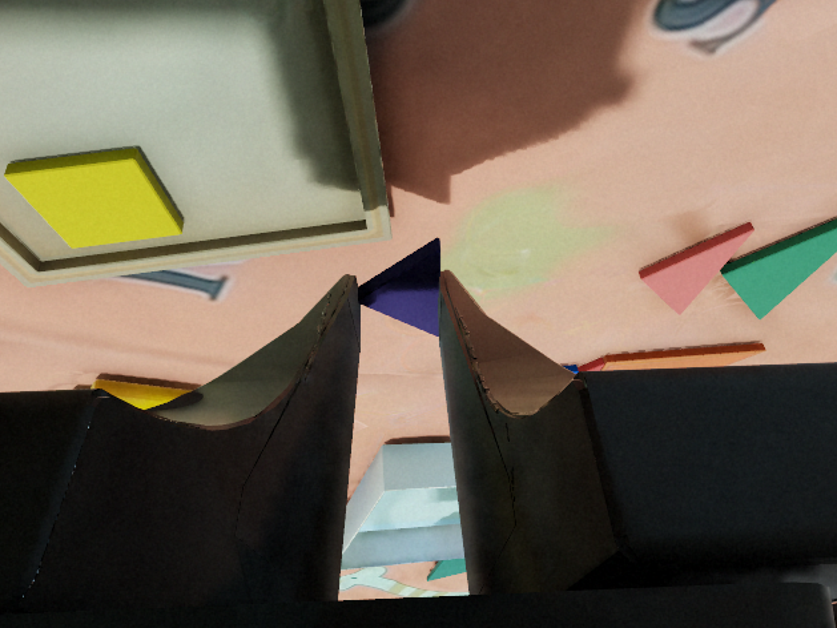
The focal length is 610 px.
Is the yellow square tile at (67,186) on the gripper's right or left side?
left
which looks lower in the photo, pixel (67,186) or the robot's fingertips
the robot's fingertips
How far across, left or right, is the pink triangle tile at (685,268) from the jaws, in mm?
right by 111 mm
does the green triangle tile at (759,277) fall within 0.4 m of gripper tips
yep
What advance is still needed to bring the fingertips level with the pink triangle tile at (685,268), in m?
0.050 m
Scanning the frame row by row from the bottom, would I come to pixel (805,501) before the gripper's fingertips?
yep
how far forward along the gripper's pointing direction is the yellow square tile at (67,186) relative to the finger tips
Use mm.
19 mm
